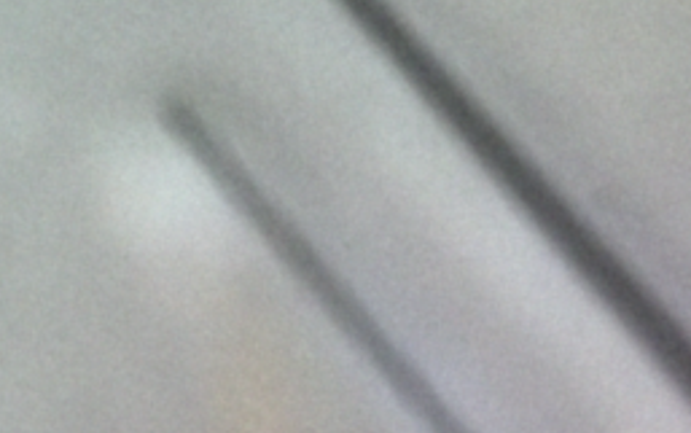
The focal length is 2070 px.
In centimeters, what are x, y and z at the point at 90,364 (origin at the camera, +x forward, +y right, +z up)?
(22.0, -2.7, -1.6)

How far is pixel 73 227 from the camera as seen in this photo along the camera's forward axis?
0.224m

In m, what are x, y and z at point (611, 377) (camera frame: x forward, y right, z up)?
(0.222, 0.028, -0.017)

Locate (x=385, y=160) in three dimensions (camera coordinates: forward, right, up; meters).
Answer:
(0.227, 0.004, 0.006)

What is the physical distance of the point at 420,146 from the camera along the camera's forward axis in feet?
0.745

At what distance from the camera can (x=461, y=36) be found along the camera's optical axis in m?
0.230

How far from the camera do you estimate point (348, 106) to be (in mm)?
228

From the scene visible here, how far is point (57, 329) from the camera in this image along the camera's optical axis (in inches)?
8.69

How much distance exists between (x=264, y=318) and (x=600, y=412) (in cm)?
3.7

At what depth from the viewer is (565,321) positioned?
0.732 feet

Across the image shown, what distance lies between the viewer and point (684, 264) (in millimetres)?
225

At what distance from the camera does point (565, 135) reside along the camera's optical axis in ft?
0.748

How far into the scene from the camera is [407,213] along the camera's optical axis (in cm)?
22.5
